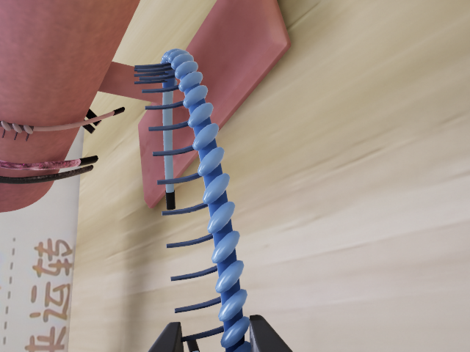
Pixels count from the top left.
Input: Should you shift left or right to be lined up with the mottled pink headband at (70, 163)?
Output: Left
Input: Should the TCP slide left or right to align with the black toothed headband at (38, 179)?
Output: Left
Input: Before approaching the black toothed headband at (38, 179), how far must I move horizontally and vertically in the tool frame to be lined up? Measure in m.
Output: 0.139 meters to the left and 0.070 meters down
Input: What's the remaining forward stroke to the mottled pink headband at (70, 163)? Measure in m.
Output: Around 0.281 meters
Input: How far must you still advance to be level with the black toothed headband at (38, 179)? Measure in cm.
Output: Around 27.2 centimeters
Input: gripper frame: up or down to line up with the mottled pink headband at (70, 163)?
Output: Down
